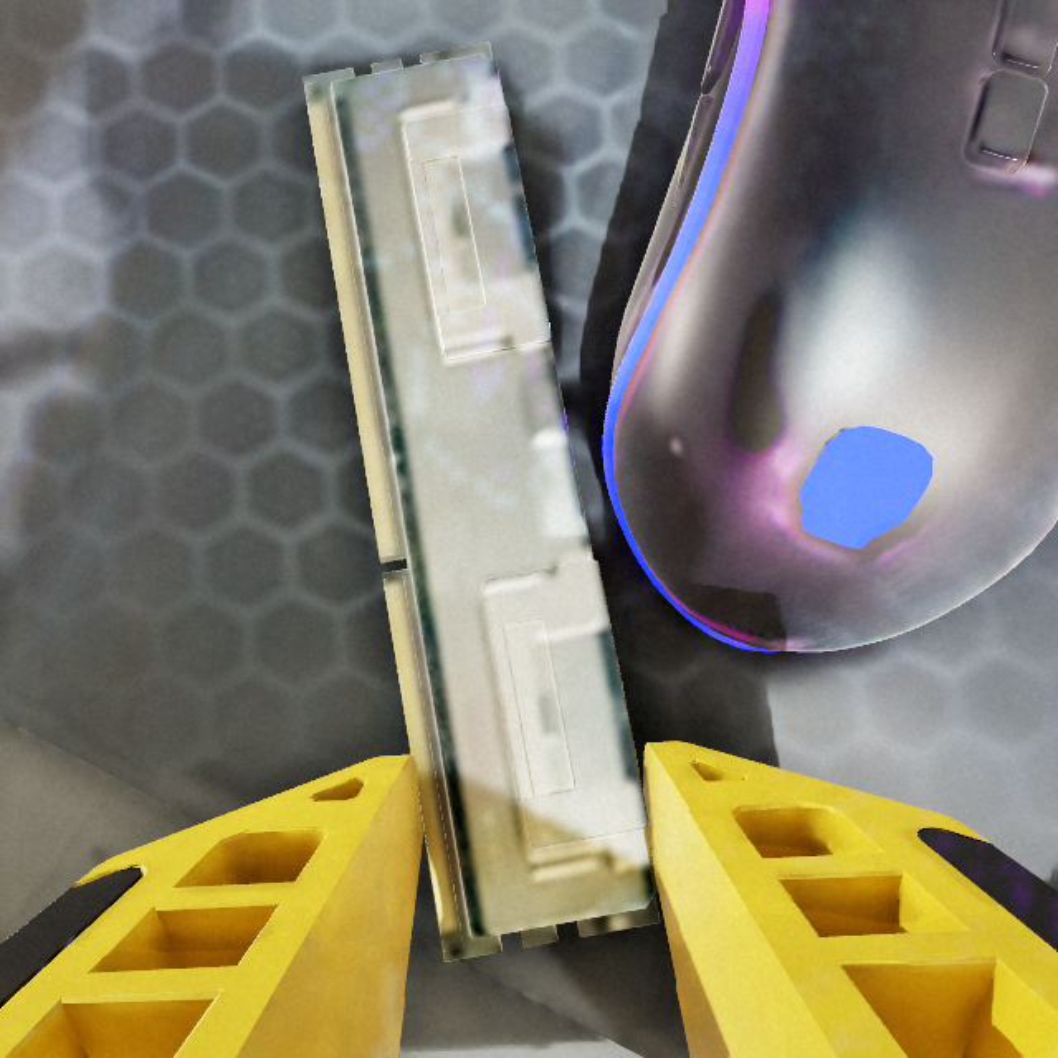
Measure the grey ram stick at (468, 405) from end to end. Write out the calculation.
Actual span ≈ 12.9 cm
Endpoints: (414, 66), (554, 941)
Apparent span = √((554 − 414)² + (941 − 66)²) = 886 px
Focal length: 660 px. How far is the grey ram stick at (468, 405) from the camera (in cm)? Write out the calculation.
Depth = focal length × actual span ÷ apparent span = 660 × 12.9 ÷ 886 = 9.6 cm
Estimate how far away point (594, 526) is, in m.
0.102
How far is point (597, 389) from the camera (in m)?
0.104
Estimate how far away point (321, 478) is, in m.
0.104
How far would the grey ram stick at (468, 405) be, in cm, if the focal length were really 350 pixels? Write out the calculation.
Depth = focal length × actual span ÷ apparent span = 350 × 12.9 ÷ 886 = 5.1 cm
